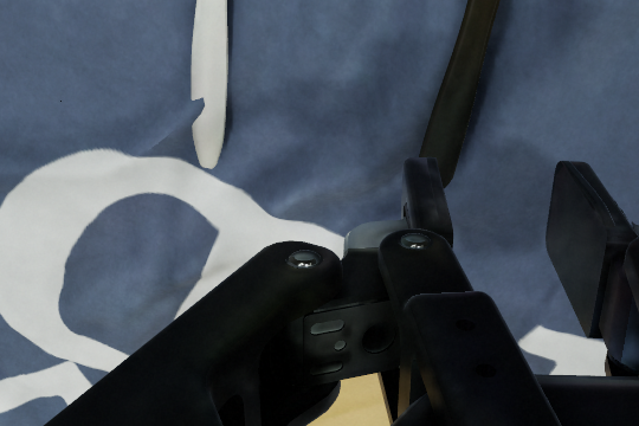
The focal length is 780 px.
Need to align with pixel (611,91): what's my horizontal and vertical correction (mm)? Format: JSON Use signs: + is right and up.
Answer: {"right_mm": 40, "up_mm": 9}
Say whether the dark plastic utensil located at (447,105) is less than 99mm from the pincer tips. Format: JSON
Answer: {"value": true}
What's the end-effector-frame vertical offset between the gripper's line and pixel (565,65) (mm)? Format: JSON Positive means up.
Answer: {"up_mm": 17}
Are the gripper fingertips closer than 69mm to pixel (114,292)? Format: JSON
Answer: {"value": false}
